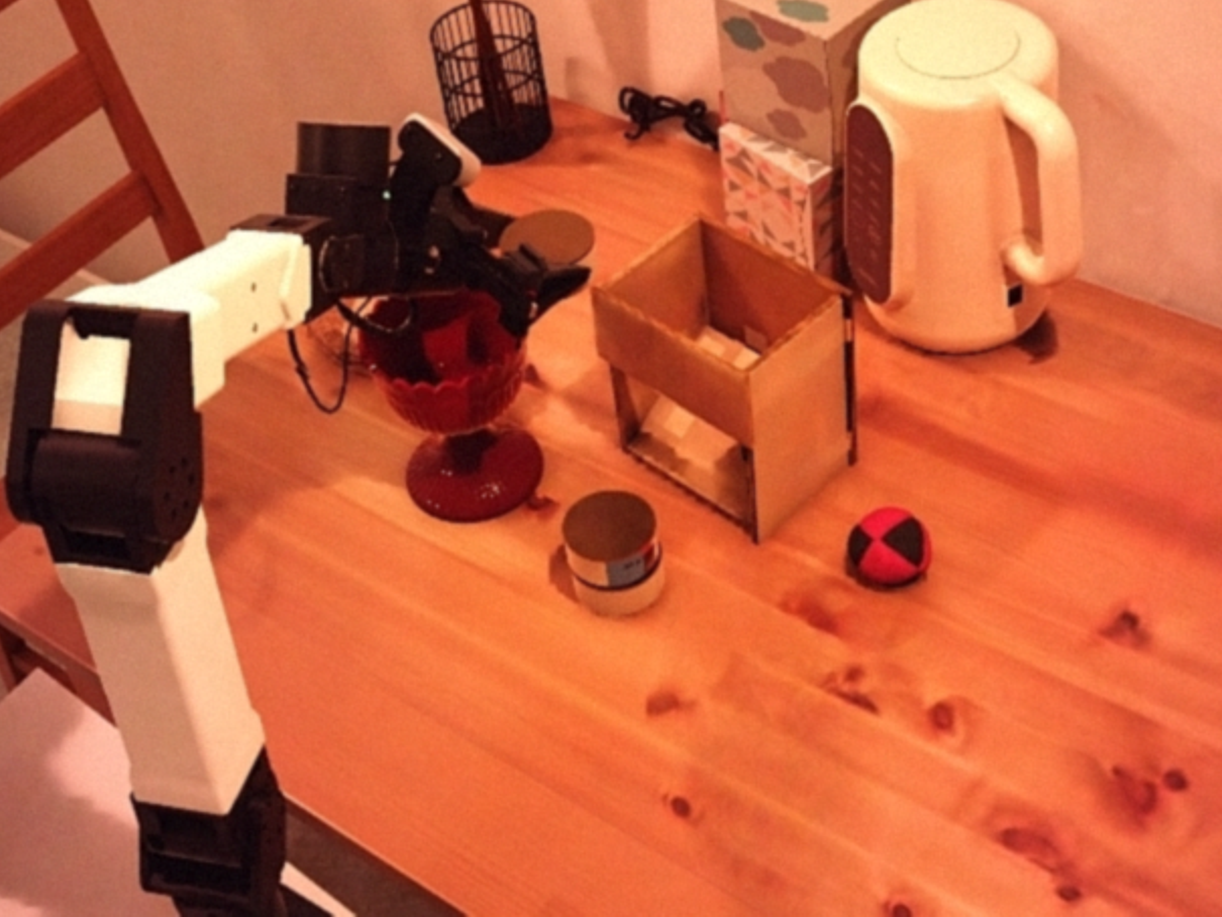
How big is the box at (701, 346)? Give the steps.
Physical size ~ 24.1 cm
Edges: (607, 281), (858, 456)
Size in the image = sqrt((858 - 607)**2 + (456 - 281)**2) = 306 px
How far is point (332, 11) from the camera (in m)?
2.107
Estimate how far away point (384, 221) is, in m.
1.299
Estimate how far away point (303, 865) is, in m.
2.208
